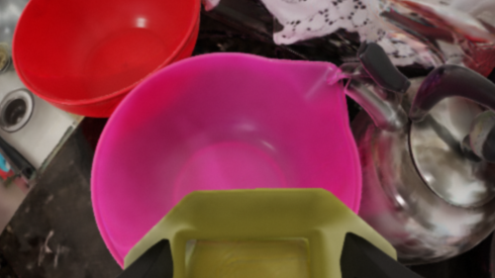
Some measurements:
Measured against the claw, the empty red mixing bowl @ (149, 8) lies left.
The empty red mixing bowl @ (149, 8) lies ahead of the gripper tips, along the gripper axis, by 35.0 centimetres.
Judging by the wrist camera, the tool tip reaches alignment with the empty red mixing bowl @ (149, 8) by moving up.
